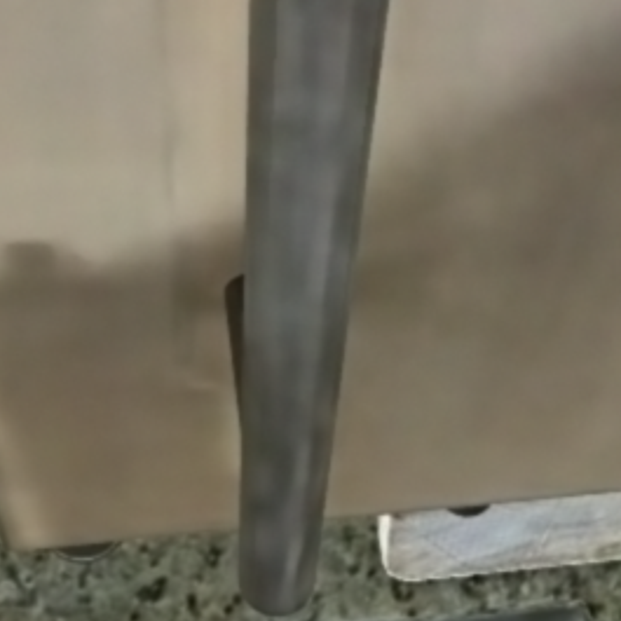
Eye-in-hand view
- the spot at pixel 453,195 camera depth (mm): 215
- the spot at pixel 408,148 camera depth (mm): 204
- the spot at pixel 373,594 camera depth (mm): 919
- the spot at pixel 312,610 camera depth (mm): 913
- the spot at pixel 462,350 camera depth (mm): 254
- the spot at pixel 216,26 camera depth (mm): 179
- depth at the spot at pixel 591,94 (mm): 199
